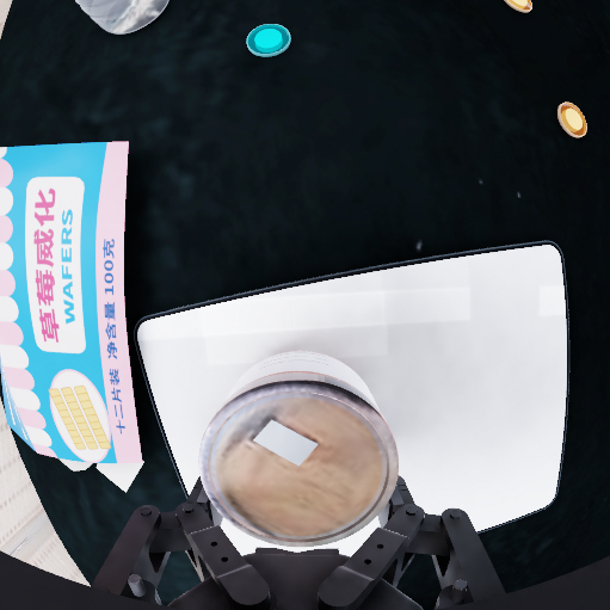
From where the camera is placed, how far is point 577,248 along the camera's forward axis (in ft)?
0.668

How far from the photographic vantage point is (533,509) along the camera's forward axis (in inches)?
8.69

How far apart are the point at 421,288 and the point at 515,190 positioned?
100 millimetres

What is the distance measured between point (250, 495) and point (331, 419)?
51mm

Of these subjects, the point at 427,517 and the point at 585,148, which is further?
the point at 585,148

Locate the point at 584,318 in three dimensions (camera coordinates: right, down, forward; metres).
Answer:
(0.213, 0.005, 0.208)

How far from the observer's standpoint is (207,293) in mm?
215

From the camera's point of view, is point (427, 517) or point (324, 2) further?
point (324, 2)

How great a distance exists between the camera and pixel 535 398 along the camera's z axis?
21.1 centimetres

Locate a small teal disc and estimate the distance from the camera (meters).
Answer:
(270,35), 0.189 meters

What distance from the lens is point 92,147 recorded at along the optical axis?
0.158 metres

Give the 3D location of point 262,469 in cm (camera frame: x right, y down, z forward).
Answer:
(-1.8, 6.8, 13.3)

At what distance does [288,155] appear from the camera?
205 millimetres

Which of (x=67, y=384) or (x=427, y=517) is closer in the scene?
(x=427, y=517)

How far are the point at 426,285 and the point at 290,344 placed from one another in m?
0.091

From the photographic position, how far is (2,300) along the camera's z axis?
15.8 centimetres

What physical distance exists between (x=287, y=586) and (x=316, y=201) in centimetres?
19.5

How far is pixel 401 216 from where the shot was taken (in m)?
0.206
